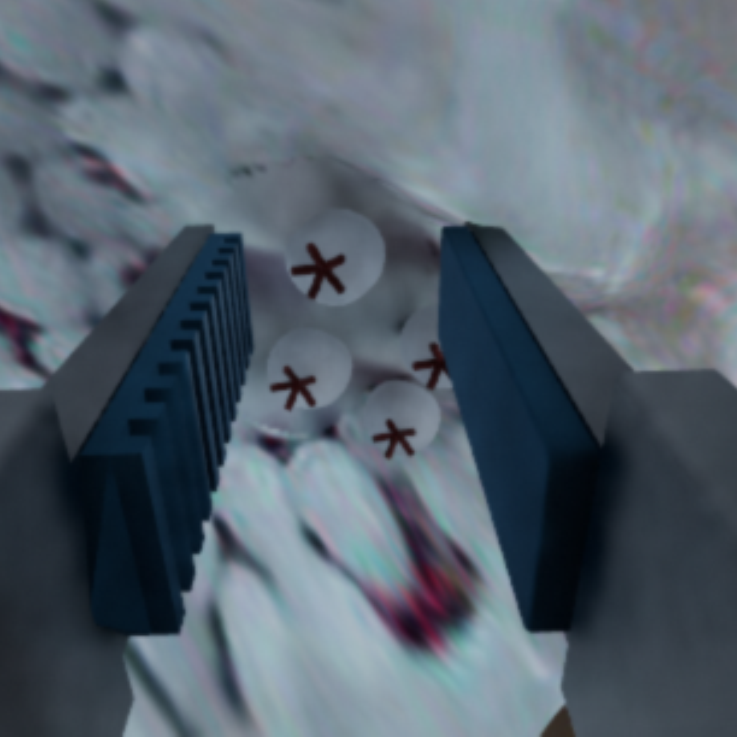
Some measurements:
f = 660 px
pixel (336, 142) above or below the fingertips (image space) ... above
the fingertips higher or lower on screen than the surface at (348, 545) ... higher
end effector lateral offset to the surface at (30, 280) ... 5 centimetres left
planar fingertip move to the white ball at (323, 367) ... 0 centimetres left, then 2 centimetres down
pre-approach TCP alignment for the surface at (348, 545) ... 0 centimetres right, then 6 centimetres down
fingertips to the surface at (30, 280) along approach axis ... 2 centimetres
